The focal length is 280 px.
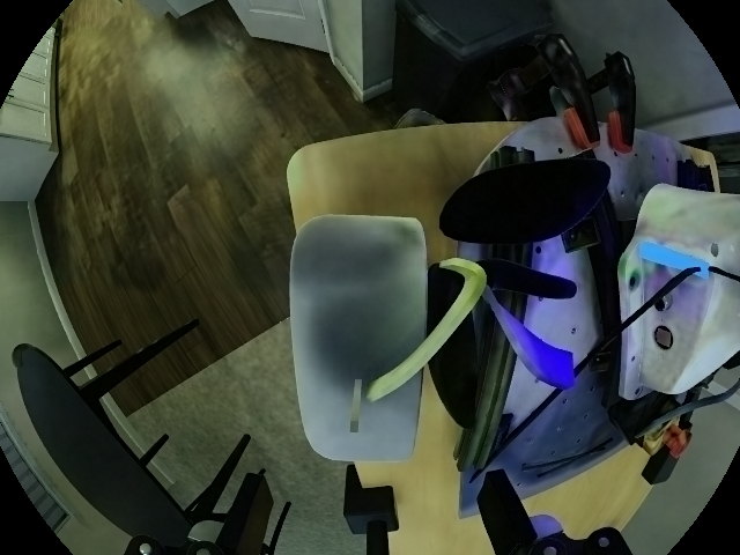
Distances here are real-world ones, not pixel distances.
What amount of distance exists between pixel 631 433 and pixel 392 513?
0.323m

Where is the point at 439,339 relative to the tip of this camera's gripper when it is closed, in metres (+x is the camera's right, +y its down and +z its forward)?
(0.023, -0.060, 0.001)

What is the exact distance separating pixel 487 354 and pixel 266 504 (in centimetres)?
16.7

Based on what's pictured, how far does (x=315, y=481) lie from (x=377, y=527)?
4.947ft

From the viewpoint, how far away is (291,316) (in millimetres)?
134

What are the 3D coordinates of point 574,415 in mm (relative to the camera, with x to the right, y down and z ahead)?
(224, 152, 224)

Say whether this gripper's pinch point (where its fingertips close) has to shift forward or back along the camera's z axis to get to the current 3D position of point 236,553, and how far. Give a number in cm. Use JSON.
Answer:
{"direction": "back", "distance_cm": 5.1}

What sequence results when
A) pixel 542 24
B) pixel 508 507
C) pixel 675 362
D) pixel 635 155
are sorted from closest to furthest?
pixel 508 507, pixel 675 362, pixel 635 155, pixel 542 24

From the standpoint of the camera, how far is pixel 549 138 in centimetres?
17.9

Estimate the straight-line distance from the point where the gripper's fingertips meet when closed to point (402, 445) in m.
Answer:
0.045

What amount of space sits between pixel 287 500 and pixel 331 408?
191.7 centimetres

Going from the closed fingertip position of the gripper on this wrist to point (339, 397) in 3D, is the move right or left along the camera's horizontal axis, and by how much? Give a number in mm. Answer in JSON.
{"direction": "left", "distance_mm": 18}

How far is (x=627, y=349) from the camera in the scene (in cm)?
17.2

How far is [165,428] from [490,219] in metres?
2.037

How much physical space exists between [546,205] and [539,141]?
0.278 ft

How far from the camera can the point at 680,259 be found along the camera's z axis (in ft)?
0.364

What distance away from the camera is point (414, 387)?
129 millimetres

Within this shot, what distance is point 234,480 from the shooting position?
4.381 feet

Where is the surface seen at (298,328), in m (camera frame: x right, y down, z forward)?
(-0.034, 0.025, 0.130)

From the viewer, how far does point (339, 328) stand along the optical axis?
0.412 ft

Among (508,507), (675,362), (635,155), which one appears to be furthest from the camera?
(635,155)

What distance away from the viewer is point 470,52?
0.440 m

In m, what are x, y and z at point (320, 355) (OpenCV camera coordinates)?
(-0.023, 0.037, 0.128)

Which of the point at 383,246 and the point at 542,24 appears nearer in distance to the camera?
the point at 383,246

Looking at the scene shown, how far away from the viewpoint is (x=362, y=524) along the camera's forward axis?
8.39 inches

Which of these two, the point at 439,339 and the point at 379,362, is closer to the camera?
the point at 439,339
